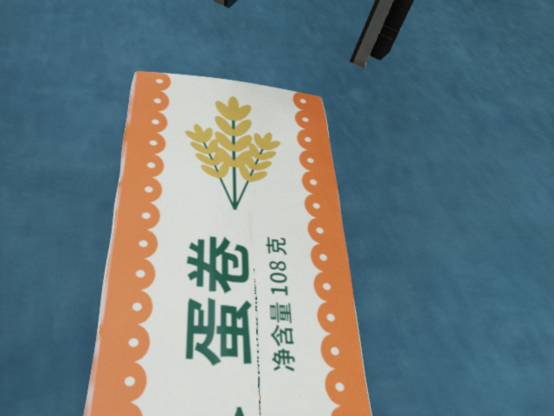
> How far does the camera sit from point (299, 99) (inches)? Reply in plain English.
Maybe 10.6 inches.
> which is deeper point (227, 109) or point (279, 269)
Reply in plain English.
Probably point (227, 109).
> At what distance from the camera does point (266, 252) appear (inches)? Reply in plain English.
It's 8.4 inches away.
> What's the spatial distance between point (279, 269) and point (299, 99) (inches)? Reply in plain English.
That's roughly 3.7 inches.
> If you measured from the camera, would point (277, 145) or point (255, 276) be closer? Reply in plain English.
Point (255, 276), by the look of it.
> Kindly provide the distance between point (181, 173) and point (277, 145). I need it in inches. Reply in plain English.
They're about 1.8 inches apart.
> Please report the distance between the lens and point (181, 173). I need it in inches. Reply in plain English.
9.0 inches or so.
